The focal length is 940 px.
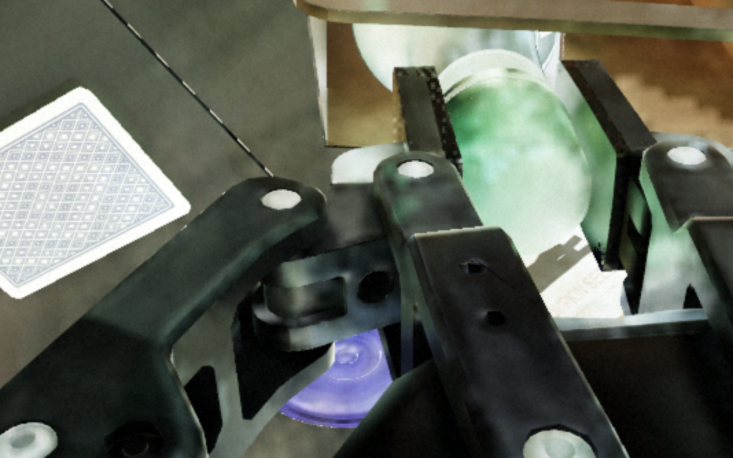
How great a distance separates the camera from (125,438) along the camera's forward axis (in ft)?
0.282

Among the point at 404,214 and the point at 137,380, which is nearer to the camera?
the point at 137,380

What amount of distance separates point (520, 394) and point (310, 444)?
1.240ft

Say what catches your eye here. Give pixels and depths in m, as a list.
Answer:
- single playing card [83, 202]: 0.352 m

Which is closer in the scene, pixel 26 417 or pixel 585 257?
pixel 26 417

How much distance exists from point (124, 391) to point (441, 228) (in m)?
0.043

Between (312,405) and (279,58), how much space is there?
170mm

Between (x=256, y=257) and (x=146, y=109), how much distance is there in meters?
0.234

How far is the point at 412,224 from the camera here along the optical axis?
0.114 metres

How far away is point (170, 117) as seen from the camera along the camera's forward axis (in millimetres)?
334

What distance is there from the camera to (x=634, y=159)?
136 mm

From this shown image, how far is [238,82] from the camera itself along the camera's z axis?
32.6cm

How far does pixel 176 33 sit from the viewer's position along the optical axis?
1.029 ft

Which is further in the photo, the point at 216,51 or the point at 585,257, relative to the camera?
the point at 585,257

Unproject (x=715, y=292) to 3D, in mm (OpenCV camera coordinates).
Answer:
(36, 7, 97)

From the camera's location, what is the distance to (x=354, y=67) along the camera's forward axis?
23.6cm

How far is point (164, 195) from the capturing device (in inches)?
13.85

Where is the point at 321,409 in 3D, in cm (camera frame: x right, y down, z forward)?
(-2.0, 8.1, 42.2)
